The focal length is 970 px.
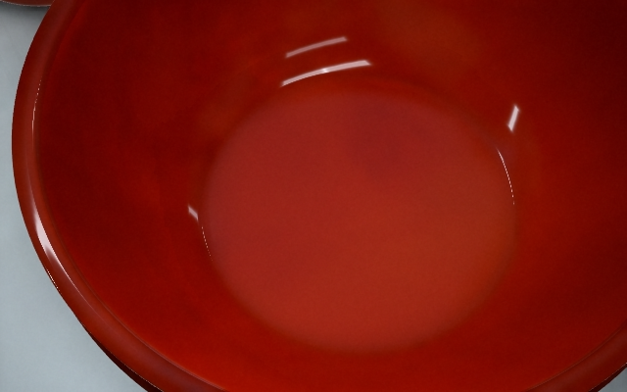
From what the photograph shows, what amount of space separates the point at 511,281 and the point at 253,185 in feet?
0.25

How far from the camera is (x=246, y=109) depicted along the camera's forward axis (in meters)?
0.28

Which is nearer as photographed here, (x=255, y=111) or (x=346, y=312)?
(x=346, y=312)

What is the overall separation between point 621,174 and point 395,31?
0.266ft

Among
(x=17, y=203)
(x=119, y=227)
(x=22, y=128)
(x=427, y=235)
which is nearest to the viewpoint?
(x=22, y=128)

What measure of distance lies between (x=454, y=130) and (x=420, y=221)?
32 millimetres

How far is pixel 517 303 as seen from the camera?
249 mm

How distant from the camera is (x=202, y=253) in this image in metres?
0.26

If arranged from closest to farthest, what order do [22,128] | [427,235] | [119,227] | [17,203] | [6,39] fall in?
[22,128], [119,227], [427,235], [17,203], [6,39]

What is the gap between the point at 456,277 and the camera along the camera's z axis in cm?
25.9

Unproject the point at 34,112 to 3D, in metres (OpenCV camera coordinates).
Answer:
(-0.064, -0.019, 0.222)

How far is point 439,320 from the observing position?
9.97 inches

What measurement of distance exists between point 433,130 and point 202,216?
0.233 feet

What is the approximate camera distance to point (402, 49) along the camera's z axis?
28.8cm

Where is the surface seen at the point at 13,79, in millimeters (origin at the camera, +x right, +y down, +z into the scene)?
(-96, -37, 312)

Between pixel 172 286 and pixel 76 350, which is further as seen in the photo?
pixel 76 350

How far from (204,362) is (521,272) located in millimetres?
90

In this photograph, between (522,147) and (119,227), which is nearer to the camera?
(119,227)

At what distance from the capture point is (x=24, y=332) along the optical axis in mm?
272

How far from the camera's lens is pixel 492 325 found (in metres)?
0.25

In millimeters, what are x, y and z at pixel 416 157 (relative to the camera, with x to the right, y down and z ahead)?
(29, -11, 277)

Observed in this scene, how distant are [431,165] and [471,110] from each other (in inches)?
0.86

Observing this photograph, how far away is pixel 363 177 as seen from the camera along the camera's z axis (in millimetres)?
274
